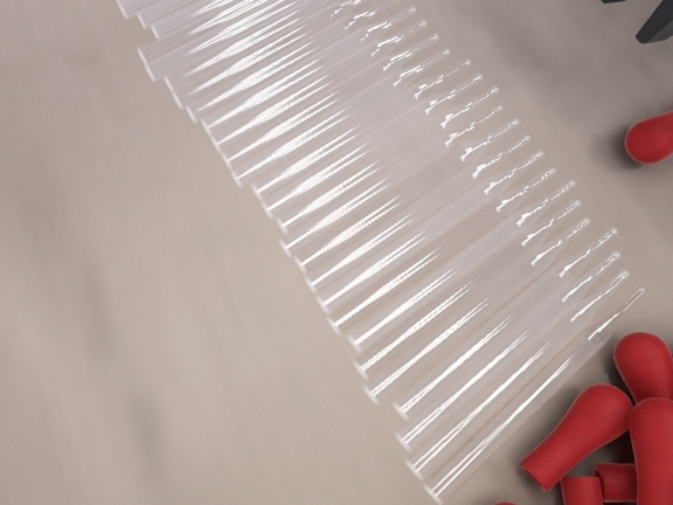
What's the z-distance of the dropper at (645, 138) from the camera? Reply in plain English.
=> The camera is 19.9 cm from the dropper at (645, 138).
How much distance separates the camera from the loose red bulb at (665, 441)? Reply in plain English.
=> I'd estimate 16.0 cm.
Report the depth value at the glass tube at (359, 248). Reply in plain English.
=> The depth is 19.6 cm.
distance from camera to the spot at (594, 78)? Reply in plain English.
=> Estimated at 22.2 cm.
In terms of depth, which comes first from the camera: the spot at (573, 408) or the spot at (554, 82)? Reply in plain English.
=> The closer one is the spot at (573, 408).
